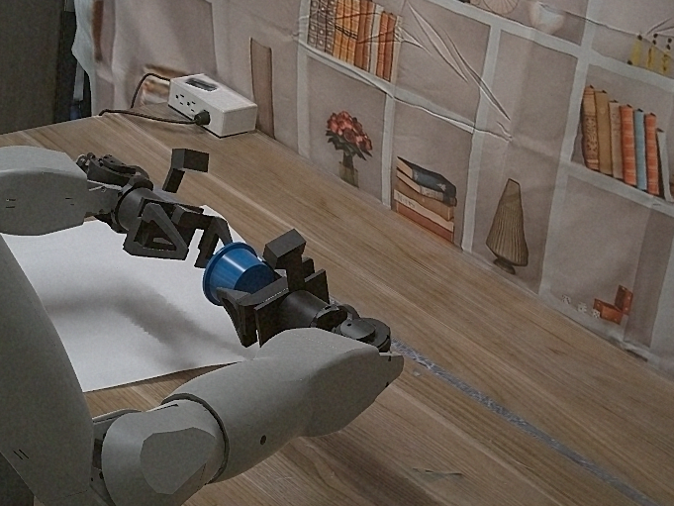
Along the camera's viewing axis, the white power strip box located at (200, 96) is 3.16 metres out.
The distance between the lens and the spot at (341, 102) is 3.00 metres.
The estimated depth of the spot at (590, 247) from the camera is 2.71 metres.
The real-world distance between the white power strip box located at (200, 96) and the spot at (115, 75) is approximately 0.26 metres.
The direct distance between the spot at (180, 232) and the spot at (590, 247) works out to 0.56 metres.
